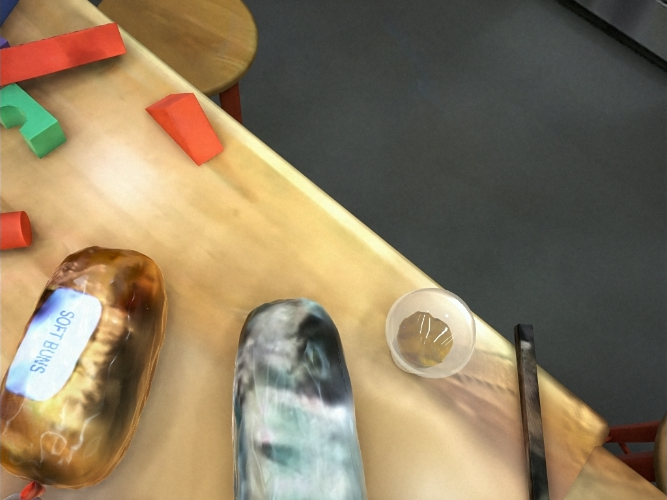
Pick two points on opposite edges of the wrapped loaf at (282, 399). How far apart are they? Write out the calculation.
Actual size ≈ 10.4 cm
Edges: (231, 400), (353, 398)
Apparent size = √((353 − 231)² + (400 − 398)²) = 122 px
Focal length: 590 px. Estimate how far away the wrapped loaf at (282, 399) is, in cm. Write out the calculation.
Depth = focal length × actual size / apparent size = 590 × 10.4 / 122 = 50.3 cm
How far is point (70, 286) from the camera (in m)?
0.51
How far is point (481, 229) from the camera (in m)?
1.88
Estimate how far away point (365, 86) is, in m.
2.07
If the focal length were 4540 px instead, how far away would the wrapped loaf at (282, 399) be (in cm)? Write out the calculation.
Depth = focal length × actual size / apparent size = 4540 × 10.4 / 122 = 387.0 cm
